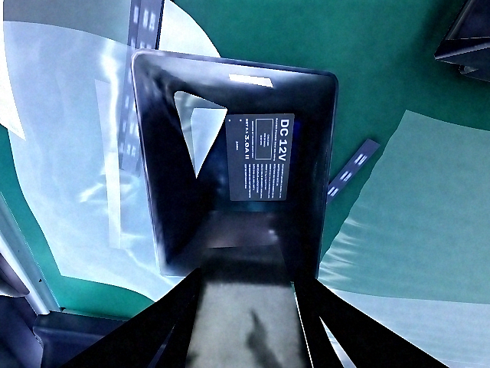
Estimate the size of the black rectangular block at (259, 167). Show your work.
True size ~ 6.9 cm
Opposite edges: (259, 114), (259, 200)
Size in the image = 200 - 114 = 86 px
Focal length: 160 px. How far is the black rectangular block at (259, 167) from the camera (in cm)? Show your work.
Distance from the camera = focal length * true size / size in the image = 160 * 6.9 / 86 = 12.8 cm
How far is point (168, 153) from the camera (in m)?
0.111
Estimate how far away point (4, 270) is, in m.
0.199
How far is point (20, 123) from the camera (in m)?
0.120
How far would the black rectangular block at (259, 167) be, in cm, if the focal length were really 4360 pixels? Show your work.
Distance from the camera = focal length * true size / size in the image = 4360 * 6.9 / 86 = 349.8 cm
